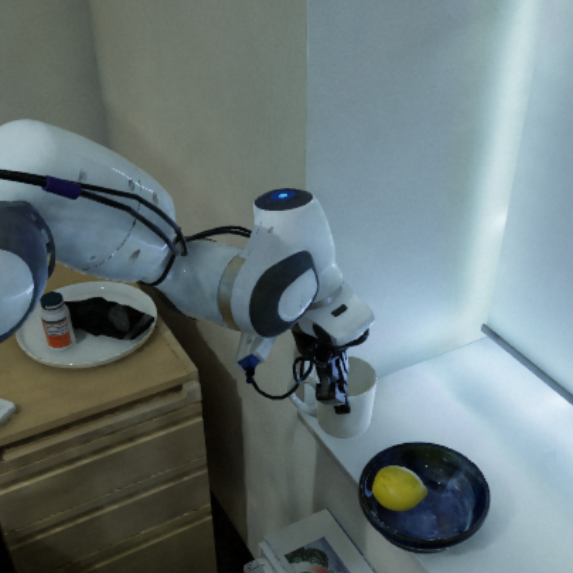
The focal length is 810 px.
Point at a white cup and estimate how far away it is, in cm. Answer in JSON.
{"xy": [361, 379], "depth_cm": 122.5}
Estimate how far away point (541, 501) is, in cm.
120.9
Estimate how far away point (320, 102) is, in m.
1.07
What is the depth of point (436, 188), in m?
1.27
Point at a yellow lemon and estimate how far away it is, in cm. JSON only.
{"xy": [401, 497], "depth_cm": 112.5}
